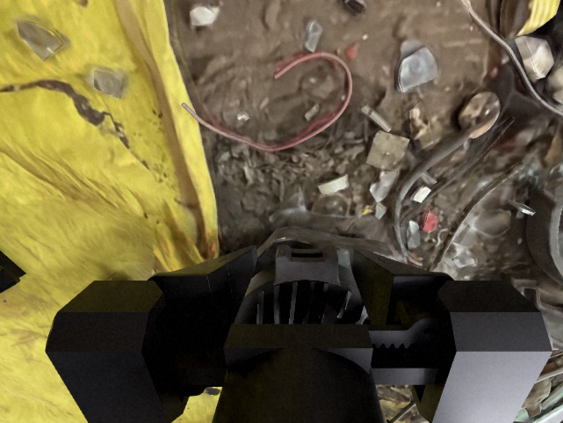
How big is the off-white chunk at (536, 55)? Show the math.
True span ≈ 3.0 cm
Endpoints: (529, 36), (544, 77)
Apparent span = √((544 - 529)² + (77 - 36)²) = 44 px
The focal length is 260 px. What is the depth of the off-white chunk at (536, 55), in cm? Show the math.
Distance from the camera = focal length · true span / apparent span = 260 · 3.0 / 44 = 17.7 cm
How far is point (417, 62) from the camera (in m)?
0.186
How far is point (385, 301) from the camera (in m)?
0.127
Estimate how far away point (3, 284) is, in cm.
25.9
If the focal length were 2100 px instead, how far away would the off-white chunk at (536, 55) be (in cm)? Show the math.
Distance from the camera = focal length · true span / apparent span = 2100 · 3.0 / 44 = 143.2 cm
